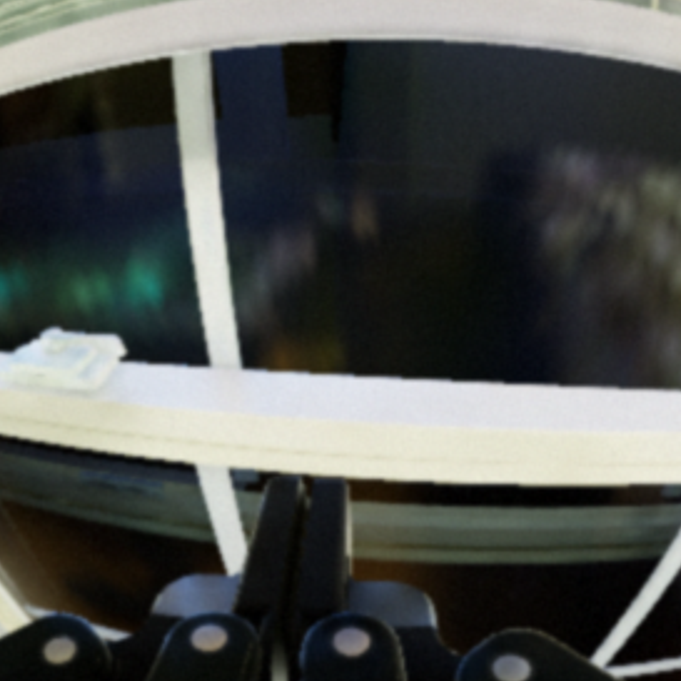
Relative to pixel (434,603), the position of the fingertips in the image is higher.
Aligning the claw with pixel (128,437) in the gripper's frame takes 10 centimetres left and 4 centimetres down.
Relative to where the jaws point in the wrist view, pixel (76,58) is 10 centimetres up.
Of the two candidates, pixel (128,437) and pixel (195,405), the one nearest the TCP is pixel (195,405).
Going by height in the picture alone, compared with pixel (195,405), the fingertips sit lower.
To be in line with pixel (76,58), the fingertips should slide 5 centimetres left.
